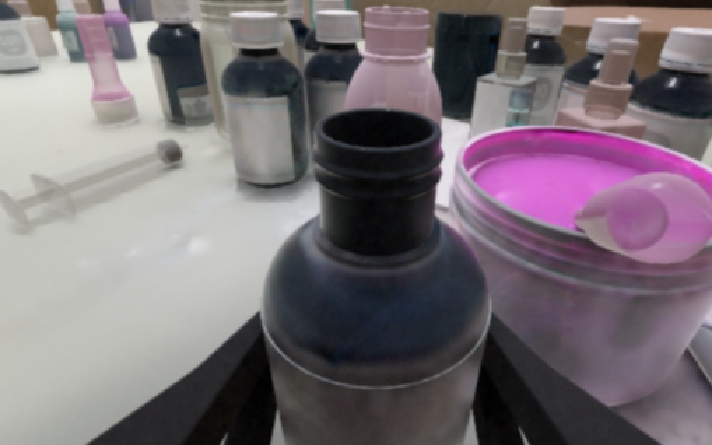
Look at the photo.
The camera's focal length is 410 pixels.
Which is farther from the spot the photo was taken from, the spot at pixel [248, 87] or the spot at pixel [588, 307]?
the spot at pixel [248, 87]

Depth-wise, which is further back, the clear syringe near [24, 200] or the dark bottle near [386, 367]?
the clear syringe

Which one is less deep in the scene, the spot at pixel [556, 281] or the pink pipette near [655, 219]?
the pink pipette near [655, 219]

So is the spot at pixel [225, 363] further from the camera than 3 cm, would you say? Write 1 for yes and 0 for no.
1

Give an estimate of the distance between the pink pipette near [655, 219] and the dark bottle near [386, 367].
about 4.6 cm

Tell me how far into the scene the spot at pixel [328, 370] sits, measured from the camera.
about 6.9 cm

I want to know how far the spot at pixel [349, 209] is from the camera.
about 6.7 cm

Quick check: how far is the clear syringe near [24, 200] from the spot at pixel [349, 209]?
about 23.5 cm

